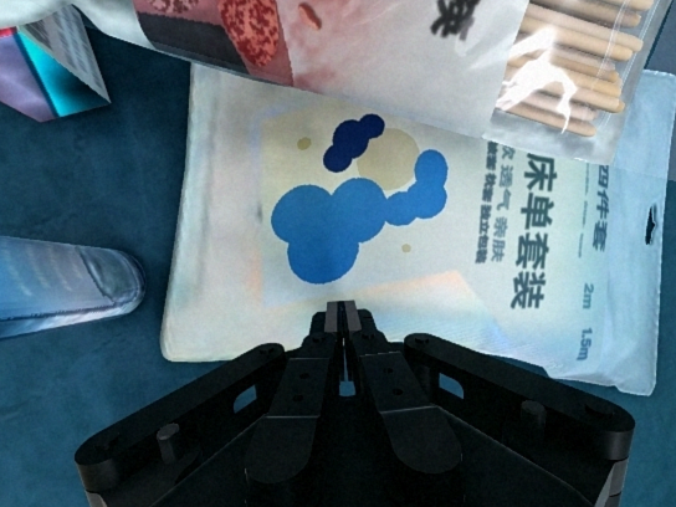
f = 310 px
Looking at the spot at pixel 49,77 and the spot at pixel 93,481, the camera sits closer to the spot at pixel 93,481.
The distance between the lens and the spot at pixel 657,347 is 235 mm.
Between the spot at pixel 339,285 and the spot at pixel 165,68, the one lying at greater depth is the spot at pixel 165,68.
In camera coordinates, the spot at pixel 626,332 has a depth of 220 mm.
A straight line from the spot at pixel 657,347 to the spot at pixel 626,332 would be 42 mm long.
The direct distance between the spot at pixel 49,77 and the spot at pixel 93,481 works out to 222 mm.
